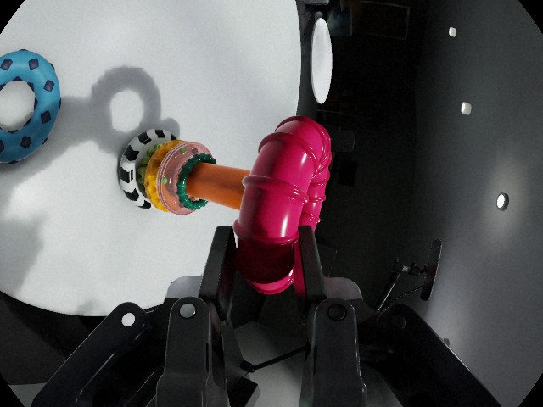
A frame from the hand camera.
1. Depth reading at the blue ring near (45,109) in inches?
About 4.0 in.
2. Give me the range from the camera to the surface at (70,325). Answer in inches.
It's about 34.0 in away.
3. Let me know the depth of the surface at (30,167). Answer in inches.
4.5 in from the camera.
4. I'd like the distance from the camera to the dark green ring near (180,183). Answer in inches.
Close to 7.9 in.
5. Tell me how far it is between the translucent pink ring near (170,158) and the blue ring near (45,109). Answer in inches.
Looks like 5.3 in.
